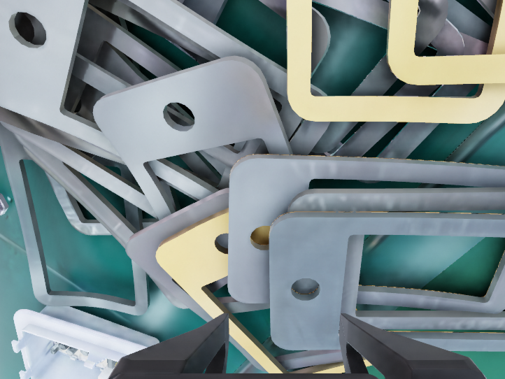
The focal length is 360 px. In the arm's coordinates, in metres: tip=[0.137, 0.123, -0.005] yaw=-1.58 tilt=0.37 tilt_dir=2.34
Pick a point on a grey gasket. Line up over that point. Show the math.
Grey gasket: at (410, 196)
Where the gripper would land: (298, 278)
Error right in the picture ≈ 0.053 m
Error up in the picture ≈ 0.050 m
Picture right, in the arm's axes = (cos(yaw), sin(yaw)) = (cos(-1.58), sin(-1.58)) = (-0.009, -1.000)
Picture up, in the arm's axes = (-sin(yaw), cos(yaw)) = (1.000, -0.009)
Move = error right · picture right + error up · picture up = 0.053 · (-0.009, -1.000) + 0.050 · (1.000, -0.009) = (0.050, -0.053) m
Goal = tip + move = (0.137, 0.123) + (0.050, -0.053) = (0.187, 0.070) m
Distance to move = √(0.050² + (-0.053)²) = 0.073 m
Lined up to begin with (within 0.02 m)? 0.073 ≥ 0.02, so no
